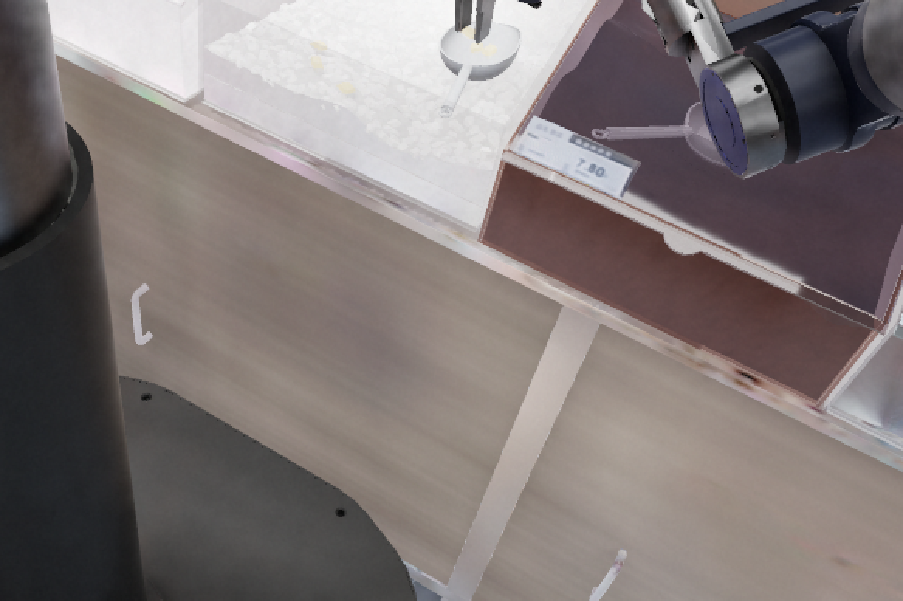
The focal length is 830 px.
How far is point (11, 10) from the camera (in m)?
0.32
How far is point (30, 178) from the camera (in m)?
0.37
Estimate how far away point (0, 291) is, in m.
0.37
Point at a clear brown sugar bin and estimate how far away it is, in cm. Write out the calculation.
Location: (694, 284)
Opposite edges: (488, 204), (848, 370)
Size in pixels = √((848 − 488)² + (370 − 204)²) = 396 px
Actual size ≈ 33.7 cm
Distance = focal length × actual size / size in pixels = 830 × 33.7 / 396 = 70.6 cm
